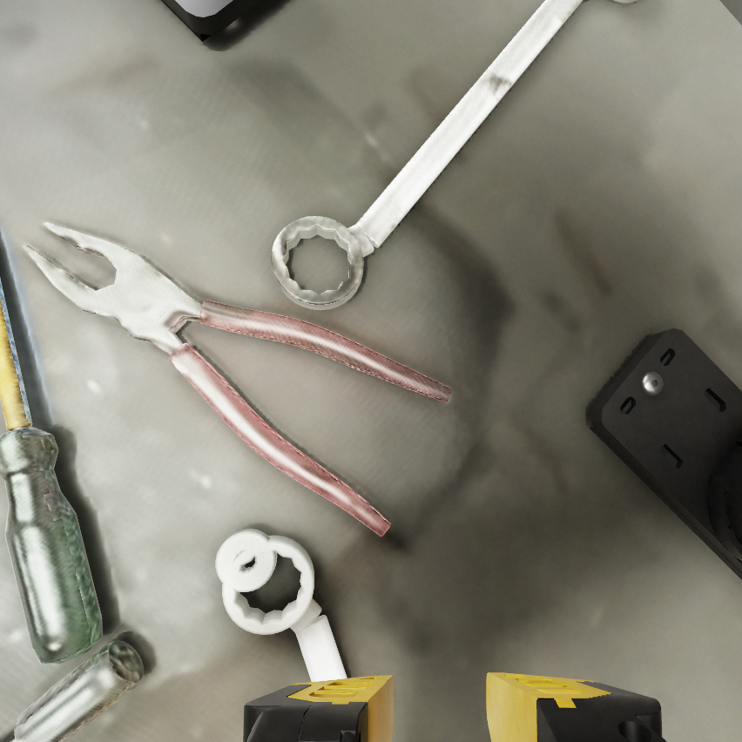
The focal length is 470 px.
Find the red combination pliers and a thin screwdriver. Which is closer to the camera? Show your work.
Red combination pliers: at (158, 318), depth: about 21.4 cm
Thin screwdriver: at (61, 715), depth: about 18.5 cm
Compare the depths: 18.5 < 21.4
Closer to the camera: thin screwdriver
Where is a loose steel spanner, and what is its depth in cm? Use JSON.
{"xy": [432, 160], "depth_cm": 24.8}
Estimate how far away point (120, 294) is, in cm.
21.2
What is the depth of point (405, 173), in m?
0.244
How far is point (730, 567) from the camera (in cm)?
26.7
